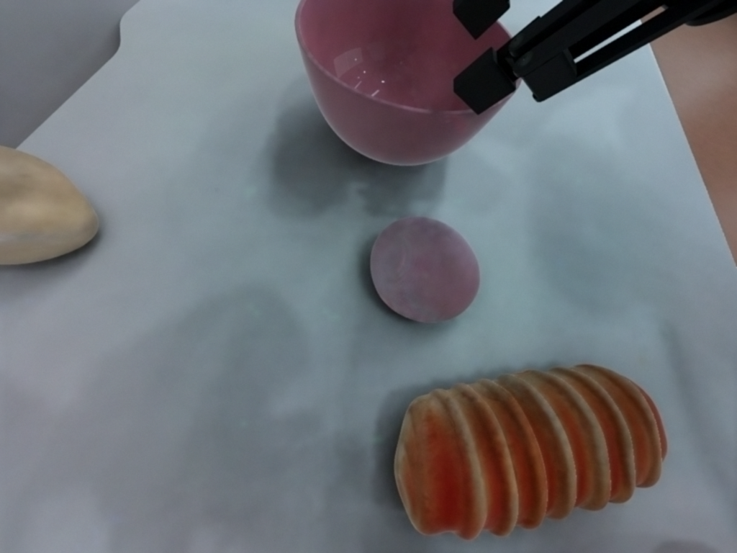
> Compute the depth of the orange striped bread near 567,449 in camera coordinates. I need it in inches.
4.5 inches
> Camera-to-point at 331,313 range in inches?
6.6 inches
> From this vantage point, how far off is the point at 209,317 in inches?
6.1 inches
> Which is closer: the point at 219,276, the point at 204,397?
The point at 204,397
